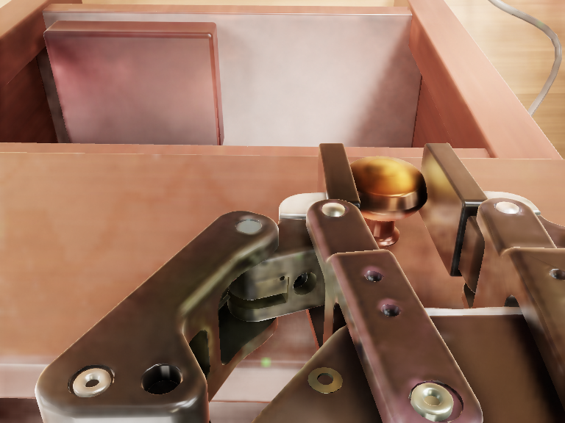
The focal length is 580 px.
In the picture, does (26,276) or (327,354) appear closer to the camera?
(327,354)

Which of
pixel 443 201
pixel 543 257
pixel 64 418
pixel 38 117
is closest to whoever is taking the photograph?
pixel 64 418

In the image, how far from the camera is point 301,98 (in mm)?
638

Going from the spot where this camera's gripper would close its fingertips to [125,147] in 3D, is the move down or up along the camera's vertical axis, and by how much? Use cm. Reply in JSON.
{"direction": "up", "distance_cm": 2.8}

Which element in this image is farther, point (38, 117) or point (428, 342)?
point (38, 117)

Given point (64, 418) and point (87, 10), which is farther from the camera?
point (87, 10)

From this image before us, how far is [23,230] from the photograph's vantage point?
18.0 cm

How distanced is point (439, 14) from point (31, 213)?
1.593 ft

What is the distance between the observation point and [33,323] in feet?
0.48

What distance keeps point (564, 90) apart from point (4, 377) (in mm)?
777

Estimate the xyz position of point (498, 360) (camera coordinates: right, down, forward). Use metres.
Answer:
(0.033, 0.023, 0.090)

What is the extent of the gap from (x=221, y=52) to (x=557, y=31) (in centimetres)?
41.7

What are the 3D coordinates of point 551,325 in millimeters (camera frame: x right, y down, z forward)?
(40, 17, 87)

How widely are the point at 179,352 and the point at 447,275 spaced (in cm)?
9.9

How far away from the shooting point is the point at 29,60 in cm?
56.2

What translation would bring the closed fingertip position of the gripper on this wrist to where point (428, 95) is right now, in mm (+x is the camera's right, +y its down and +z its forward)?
(120, -107, 422)

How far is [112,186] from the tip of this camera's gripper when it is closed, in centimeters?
9.2

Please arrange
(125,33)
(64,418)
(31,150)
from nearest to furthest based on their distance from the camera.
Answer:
1. (64,418)
2. (31,150)
3. (125,33)

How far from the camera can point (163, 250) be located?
172 millimetres

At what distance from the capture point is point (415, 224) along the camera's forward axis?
18.3cm

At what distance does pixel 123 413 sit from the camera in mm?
77

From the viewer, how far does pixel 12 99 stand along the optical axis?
0.57m

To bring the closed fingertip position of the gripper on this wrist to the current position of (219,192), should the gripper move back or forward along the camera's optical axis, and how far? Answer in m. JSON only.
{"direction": "forward", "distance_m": 0.028}

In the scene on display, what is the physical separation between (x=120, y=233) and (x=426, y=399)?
0.13 metres

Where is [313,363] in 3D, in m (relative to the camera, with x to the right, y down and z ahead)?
(0.005, 0.023, 0.090)

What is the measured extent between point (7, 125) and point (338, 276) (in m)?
0.55

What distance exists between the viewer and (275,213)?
0.616ft
